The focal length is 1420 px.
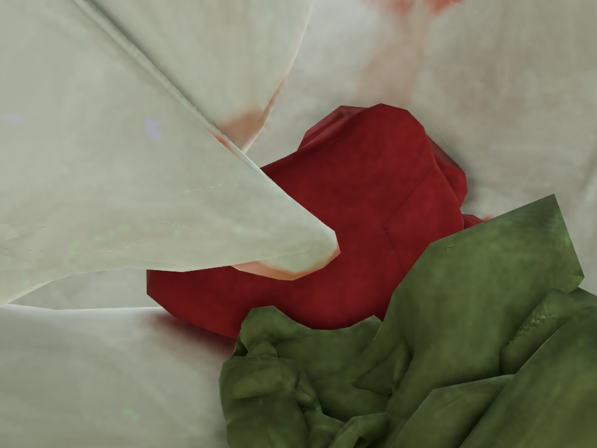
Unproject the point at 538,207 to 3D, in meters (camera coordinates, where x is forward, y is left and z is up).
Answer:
(0.237, -0.040, 0.003)

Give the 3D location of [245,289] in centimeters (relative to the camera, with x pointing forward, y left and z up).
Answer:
(27.2, 1.0, -1.3)

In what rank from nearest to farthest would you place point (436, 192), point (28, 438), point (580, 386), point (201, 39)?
point (201, 39) < point (580, 386) < point (28, 438) < point (436, 192)

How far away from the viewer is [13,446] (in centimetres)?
21.6

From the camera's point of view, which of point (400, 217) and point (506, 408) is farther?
point (400, 217)

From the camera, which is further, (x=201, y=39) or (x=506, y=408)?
(x=506, y=408)

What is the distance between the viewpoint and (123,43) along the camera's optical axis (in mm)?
131

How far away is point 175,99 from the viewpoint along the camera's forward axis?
14.2 cm

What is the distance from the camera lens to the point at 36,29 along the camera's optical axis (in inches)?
4.82

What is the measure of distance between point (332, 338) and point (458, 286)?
37 mm

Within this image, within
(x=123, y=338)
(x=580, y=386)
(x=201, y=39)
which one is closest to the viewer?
(x=201, y=39)

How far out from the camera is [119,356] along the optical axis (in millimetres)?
256

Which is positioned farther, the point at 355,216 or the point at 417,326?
the point at 355,216

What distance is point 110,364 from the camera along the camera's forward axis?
25.1cm

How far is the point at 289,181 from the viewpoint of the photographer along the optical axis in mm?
287

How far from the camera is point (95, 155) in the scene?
0.134 metres

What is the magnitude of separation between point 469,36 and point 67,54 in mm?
216

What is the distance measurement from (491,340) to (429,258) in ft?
0.073

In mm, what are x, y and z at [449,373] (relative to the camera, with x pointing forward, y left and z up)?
(210, -22, -22)

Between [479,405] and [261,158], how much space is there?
18.7 cm

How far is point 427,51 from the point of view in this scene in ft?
1.131

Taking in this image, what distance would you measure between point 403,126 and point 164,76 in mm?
155

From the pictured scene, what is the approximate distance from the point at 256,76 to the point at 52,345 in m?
0.115
